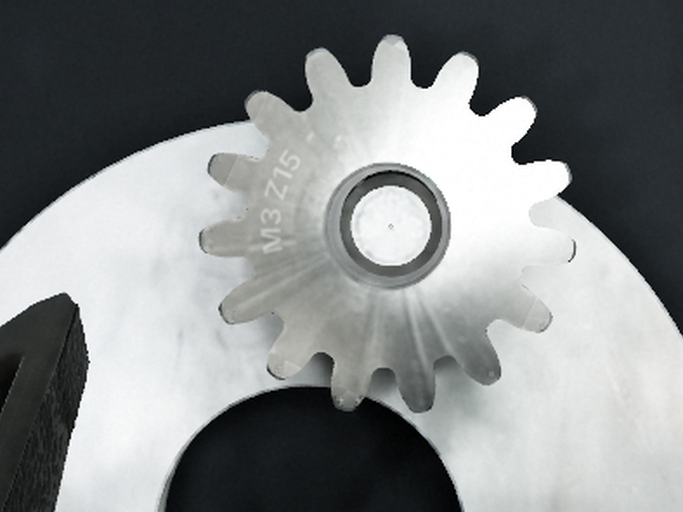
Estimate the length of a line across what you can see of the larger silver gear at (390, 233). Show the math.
Real span: about 4.4 cm
Edges: (315, 48), (441, 357)
Apparent span = sqrt((441 - 315)^2 + (357 - 48)^2) = 334 px
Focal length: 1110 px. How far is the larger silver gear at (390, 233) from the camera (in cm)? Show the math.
Depth = focal length * real span / apparent span = 1110 * 4.4 / 334 = 14.6 cm
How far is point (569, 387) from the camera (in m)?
0.178
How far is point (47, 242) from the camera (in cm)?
17.9
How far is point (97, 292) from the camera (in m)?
0.179
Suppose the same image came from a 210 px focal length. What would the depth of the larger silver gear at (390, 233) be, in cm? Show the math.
Depth = focal length * real span / apparent span = 210 * 4.4 / 334 = 2.8 cm
